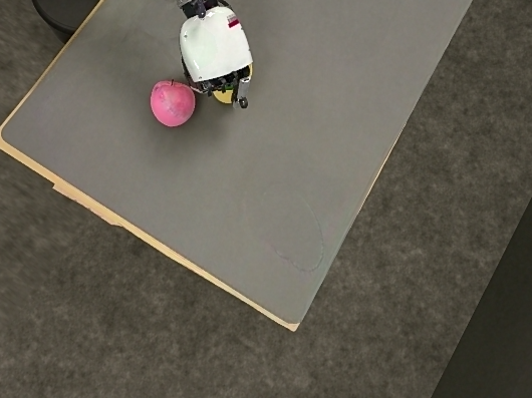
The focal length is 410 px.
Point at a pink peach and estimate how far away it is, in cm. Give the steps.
Pixel: (164, 103)
Endpoints: (150, 102), (194, 102)
Size in pixels = 194 - 150 = 44 px
Physical size: about 7.3 cm
Depth = focal length * physical size / size in pixels = 410 * 7.3 / 44 = 68.0 cm
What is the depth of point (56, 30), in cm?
141.8
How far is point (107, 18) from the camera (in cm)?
78.2
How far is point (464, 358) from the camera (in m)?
1.318
